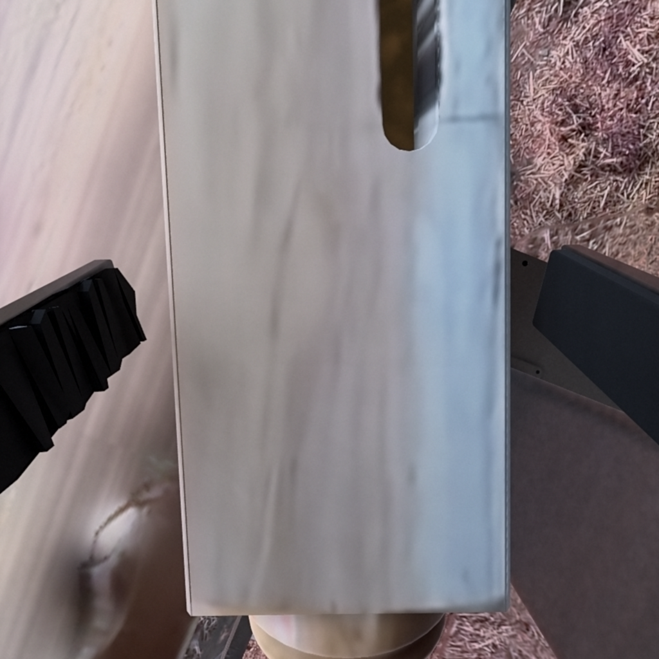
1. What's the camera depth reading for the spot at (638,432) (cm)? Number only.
21.6
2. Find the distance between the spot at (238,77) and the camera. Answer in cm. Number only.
7.7
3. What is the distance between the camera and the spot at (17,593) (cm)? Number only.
15.6
